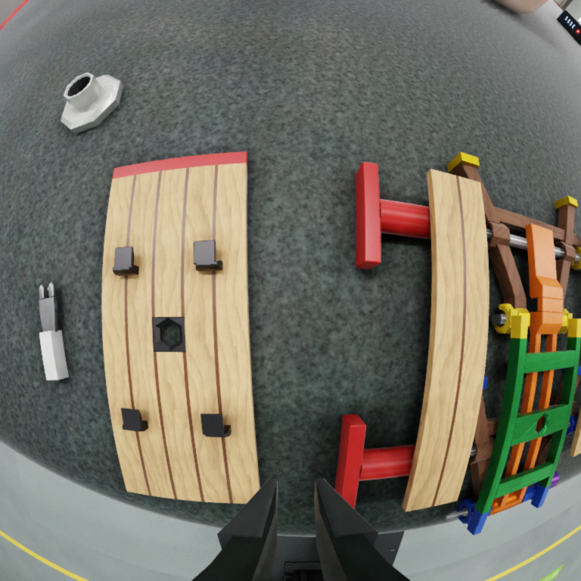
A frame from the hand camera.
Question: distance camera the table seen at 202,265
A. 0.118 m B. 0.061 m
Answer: A

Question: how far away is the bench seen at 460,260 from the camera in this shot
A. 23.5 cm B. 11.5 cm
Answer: B

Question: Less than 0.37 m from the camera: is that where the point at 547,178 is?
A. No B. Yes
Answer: B

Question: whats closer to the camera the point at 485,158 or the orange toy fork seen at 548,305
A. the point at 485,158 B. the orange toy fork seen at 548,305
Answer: B

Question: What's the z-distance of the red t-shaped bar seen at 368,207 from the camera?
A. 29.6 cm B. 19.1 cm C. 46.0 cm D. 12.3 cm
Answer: D

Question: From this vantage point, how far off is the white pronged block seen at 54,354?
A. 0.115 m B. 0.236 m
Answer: A

